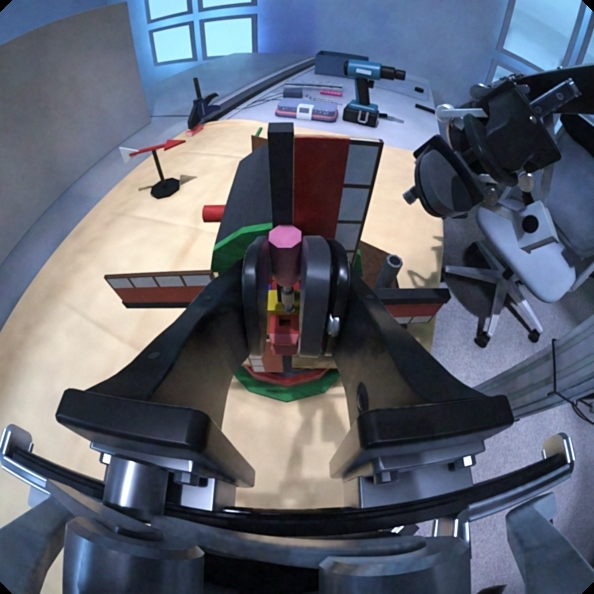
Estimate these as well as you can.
For this image, is the storage case at x=312, y=110 less than 40 cm away from the camera?
Answer: No
Range to the drill at x=368, y=116? In centimetres, please.
Answer: About 69.8 cm
Please identify which of the spot at pixel x=230, y=511 and the weather vane at x=170, y=186 is nearest the camera.
Answer: The spot at pixel x=230, y=511
Depth estimate for the spot at pixel x=456, y=229, please. In centimetres, please.
Answer: About 155.5 cm
Is the spot at pixel x=498, y=457 nearer the camera than the spot at pixel x=89, y=271, or is it the reverse?
Answer: The spot at pixel x=89, y=271
Depth to the spot at pixel x=73, y=121, please. In centimetres, please.
Answer: About 47.3 cm
Give an estimate of the distance between the storage case at x=312, y=110 and the drill at x=368, y=116. In centimetres, please.
Answer: About 16.6 cm
